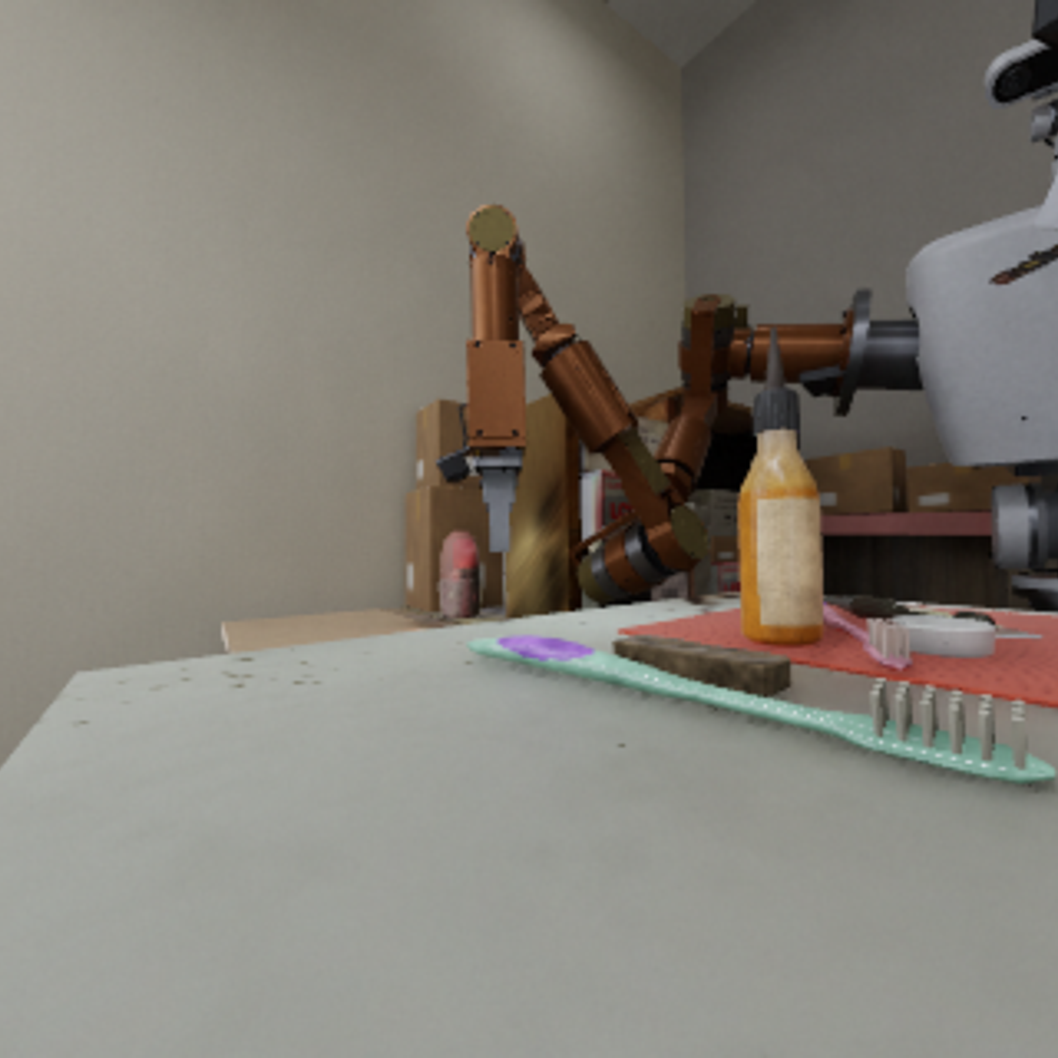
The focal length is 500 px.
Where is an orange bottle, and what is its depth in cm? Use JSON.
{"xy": [781, 603], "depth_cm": 19.5}
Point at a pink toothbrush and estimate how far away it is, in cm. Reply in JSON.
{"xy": [881, 643], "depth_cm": 16.4}
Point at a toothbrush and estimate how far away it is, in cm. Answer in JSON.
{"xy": [884, 738], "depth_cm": 10.1}
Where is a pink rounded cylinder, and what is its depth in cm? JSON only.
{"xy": [457, 573], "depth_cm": 83.7}
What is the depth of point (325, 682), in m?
0.163
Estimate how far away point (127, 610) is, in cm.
77.5
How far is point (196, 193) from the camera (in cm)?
84.6
